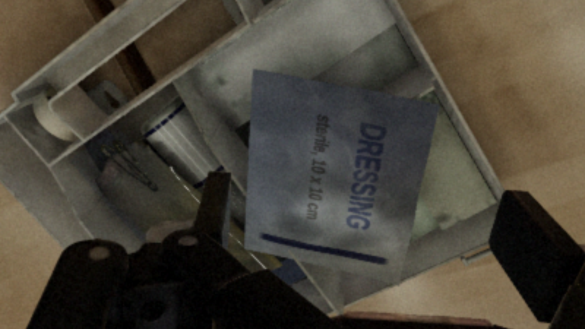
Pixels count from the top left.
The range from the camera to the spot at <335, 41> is 24.9 centimeters.
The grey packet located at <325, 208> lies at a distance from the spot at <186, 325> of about 13.8 centimeters.
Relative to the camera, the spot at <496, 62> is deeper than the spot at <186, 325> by 15.3 centimeters.
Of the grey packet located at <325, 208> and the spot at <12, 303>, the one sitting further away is the spot at <12, 303>.
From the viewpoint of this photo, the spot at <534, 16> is 25.9 centimeters away.
